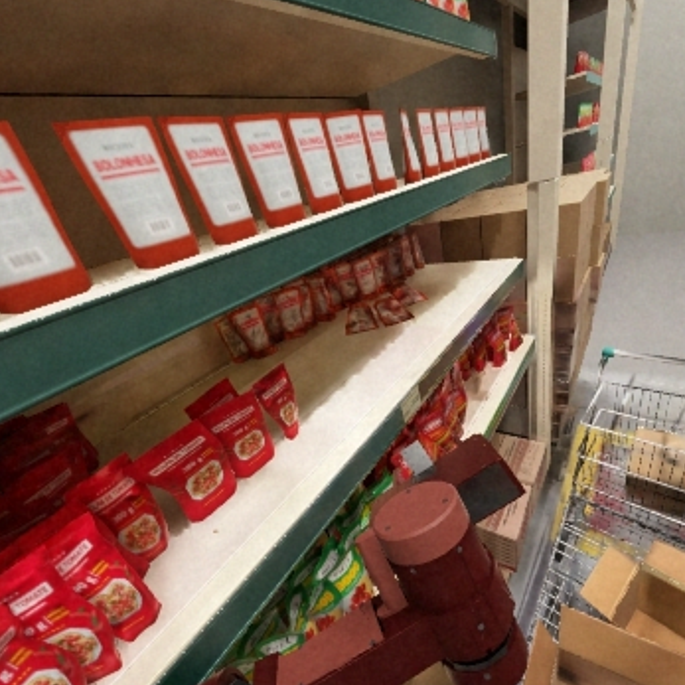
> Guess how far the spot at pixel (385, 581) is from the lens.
0.18 metres.
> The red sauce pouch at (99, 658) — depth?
0.42 metres.
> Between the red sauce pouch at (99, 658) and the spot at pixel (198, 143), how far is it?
0.69 metres.
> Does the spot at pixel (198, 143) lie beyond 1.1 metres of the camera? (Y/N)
N.
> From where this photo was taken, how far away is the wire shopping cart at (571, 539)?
1.23 metres.
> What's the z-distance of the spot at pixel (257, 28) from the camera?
0.81 metres.
